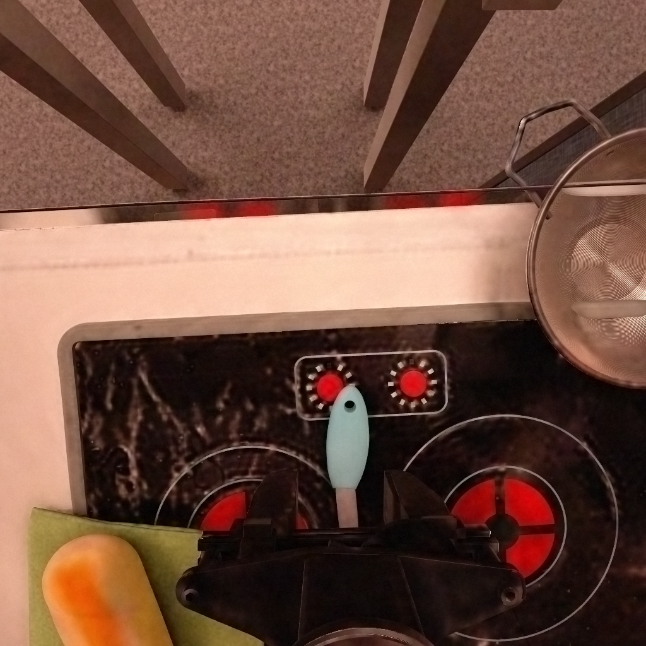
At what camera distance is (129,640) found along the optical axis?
0.172 meters

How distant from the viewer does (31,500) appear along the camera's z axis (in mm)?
204

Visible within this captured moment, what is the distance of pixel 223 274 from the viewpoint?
19.7cm

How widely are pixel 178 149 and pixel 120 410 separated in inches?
29.33

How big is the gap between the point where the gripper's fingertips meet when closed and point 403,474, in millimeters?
29

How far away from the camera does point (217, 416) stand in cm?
19.7

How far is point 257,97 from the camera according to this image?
0.814 metres

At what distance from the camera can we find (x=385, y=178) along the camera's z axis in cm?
74.7

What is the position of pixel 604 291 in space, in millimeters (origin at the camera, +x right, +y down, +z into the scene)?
(127, -14, 195)

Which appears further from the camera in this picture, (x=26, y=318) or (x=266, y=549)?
(x=26, y=318)

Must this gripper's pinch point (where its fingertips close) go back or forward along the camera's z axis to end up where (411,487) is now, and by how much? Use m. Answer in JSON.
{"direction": "back", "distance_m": 0.024}

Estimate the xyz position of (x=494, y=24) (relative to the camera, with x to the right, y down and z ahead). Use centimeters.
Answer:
(31.8, -55.5, 80.6)

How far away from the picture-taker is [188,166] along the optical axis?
821mm

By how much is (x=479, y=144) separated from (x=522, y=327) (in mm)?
740

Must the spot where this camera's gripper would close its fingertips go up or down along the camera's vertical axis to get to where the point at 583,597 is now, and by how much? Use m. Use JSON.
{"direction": "down", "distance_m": 0.053}

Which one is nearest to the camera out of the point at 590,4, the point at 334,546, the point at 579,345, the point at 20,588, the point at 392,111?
the point at 334,546

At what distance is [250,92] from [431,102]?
48.1cm

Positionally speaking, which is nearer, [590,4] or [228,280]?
[228,280]

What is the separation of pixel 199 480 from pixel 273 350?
69mm

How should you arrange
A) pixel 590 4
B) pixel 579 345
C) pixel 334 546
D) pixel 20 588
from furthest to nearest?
1. pixel 590 4
2. pixel 20 588
3. pixel 579 345
4. pixel 334 546

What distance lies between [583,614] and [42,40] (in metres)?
0.563

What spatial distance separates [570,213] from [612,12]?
0.920m

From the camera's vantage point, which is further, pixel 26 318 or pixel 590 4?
pixel 590 4

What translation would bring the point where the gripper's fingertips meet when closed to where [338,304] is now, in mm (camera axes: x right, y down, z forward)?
(-1, -84, 6)

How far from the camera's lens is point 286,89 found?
0.813 metres

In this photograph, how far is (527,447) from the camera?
7.80 inches

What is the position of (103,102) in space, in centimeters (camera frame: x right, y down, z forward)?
(-24.9, -25.0, 49.1)
